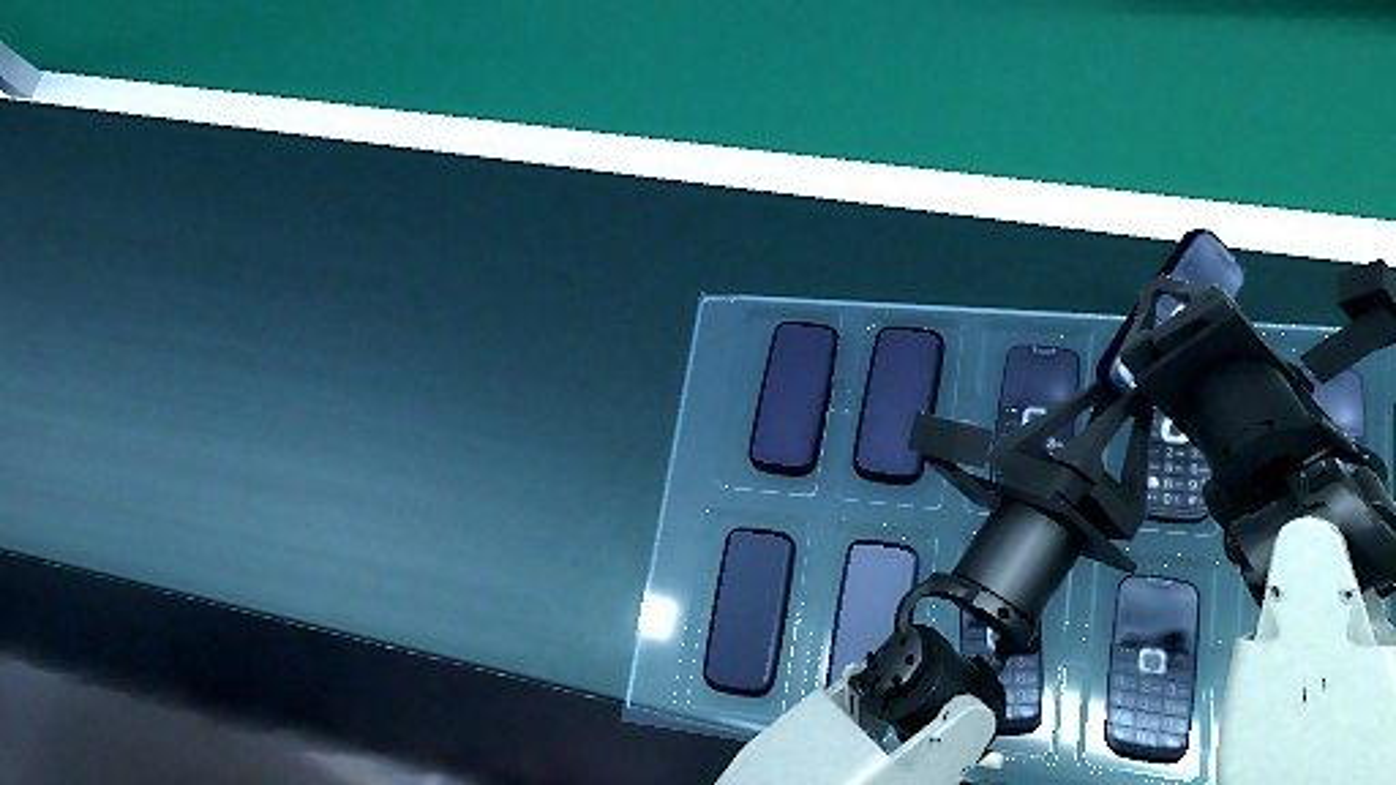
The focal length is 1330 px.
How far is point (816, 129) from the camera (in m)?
1.092
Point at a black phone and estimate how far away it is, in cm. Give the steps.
Location: (1143, 609)
Opposite edges: (1144, 763), (1161, 575)
Apparent size = √((1161 − 1144)² + (763 − 575)²) = 189 px
Actual size ≈ 12.2 cm
Distance = focal length × actual size ÷ apparent size = 1330 × 12.2 ÷ 189 = 85.9 cm
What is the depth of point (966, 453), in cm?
73.5
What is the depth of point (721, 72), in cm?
113.7
